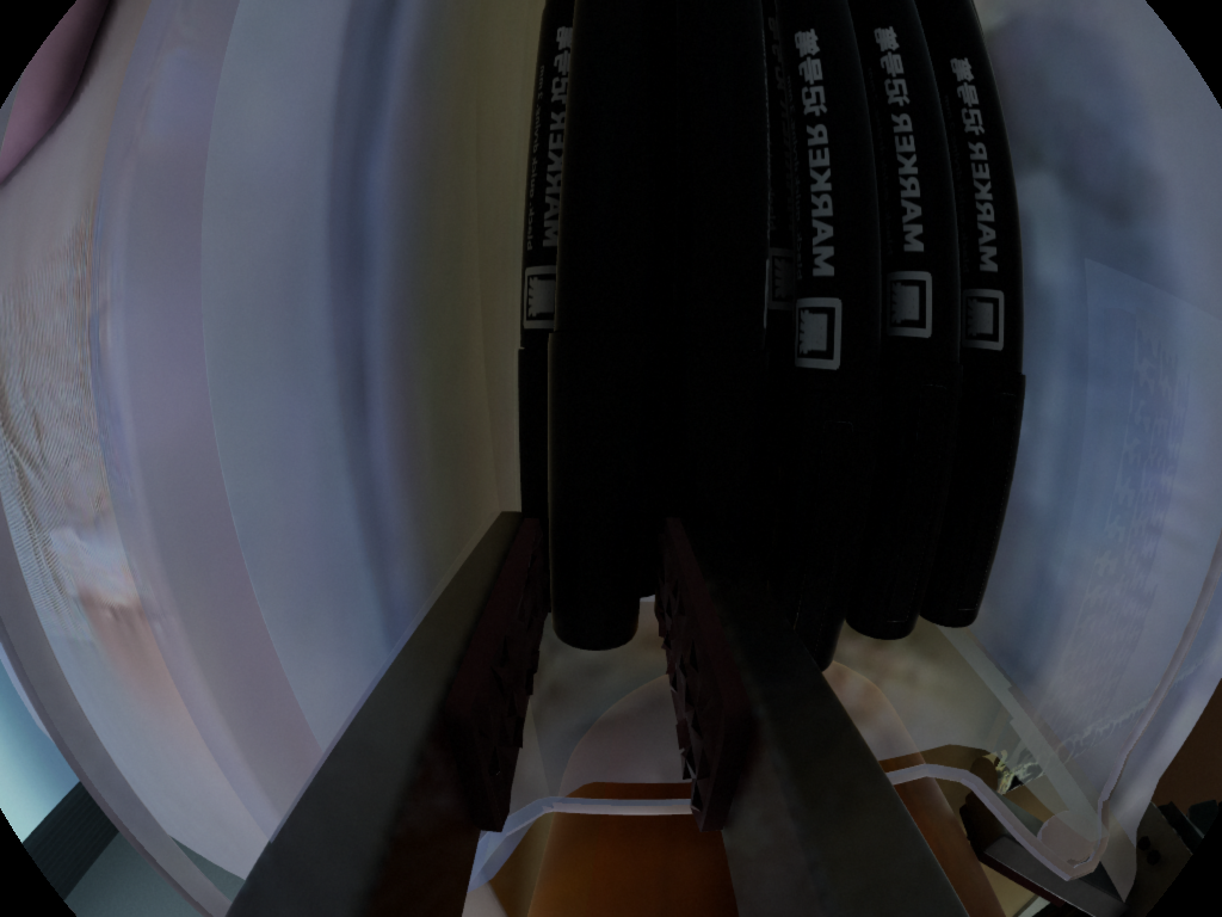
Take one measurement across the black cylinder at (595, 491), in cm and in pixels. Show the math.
Real size: about 1.4 cm
Edge pixels: (548, 491), (647, 491)
Apparent size = 647 - 548 = 99 px
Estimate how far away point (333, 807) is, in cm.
1.9
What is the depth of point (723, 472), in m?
0.07
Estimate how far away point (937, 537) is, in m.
0.07
